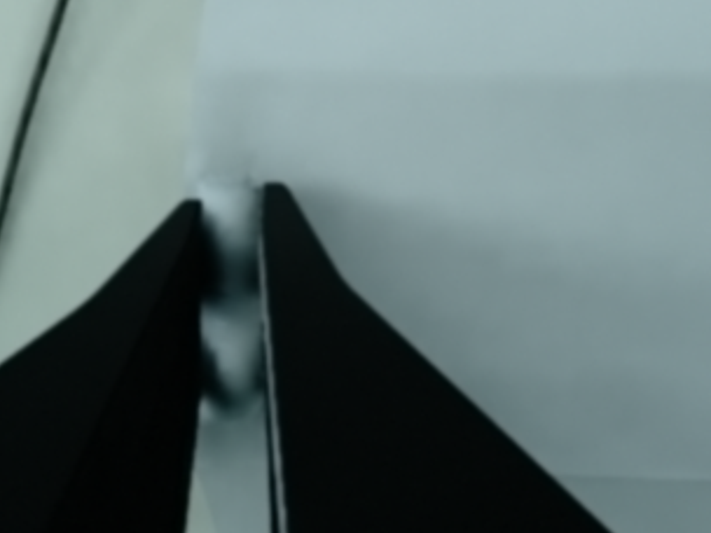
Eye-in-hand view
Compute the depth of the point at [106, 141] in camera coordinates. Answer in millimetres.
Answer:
Looks like 278 millimeters.
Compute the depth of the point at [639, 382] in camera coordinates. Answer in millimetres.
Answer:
Looks like 117 millimeters.
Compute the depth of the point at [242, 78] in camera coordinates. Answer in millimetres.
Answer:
Looks like 104 millimeters.
